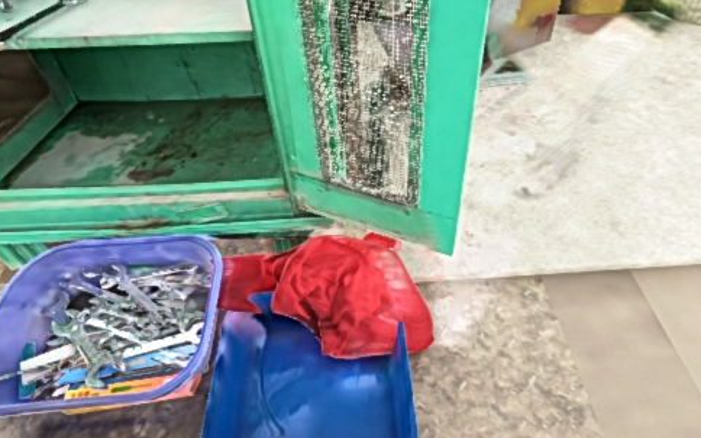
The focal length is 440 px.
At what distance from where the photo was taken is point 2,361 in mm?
684

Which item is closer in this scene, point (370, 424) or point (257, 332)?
point (370, 424)

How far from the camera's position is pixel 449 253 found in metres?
0.596

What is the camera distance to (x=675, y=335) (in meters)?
0.676

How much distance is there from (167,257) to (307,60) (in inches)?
16.76

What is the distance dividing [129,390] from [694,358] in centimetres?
79.2

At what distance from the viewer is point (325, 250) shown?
0.663 meters

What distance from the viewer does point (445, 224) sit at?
0.559 meters

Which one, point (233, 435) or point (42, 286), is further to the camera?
point (42, 286)

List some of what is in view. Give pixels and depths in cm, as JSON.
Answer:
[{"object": "red cloth", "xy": [328, 300], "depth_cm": 63.8}]

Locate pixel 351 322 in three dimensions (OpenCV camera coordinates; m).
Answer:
(0.009, 0.127, 0.633)

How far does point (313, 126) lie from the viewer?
21.38 inches

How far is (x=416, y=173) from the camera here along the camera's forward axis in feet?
1.727

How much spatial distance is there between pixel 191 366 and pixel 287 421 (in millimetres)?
149

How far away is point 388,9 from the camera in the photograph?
84.7 cm

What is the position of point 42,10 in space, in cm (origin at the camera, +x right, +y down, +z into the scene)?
(-39.0, -27.5, 55.4)

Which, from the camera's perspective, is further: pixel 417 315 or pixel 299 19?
pixel 417 315

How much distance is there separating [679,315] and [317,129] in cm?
64.1
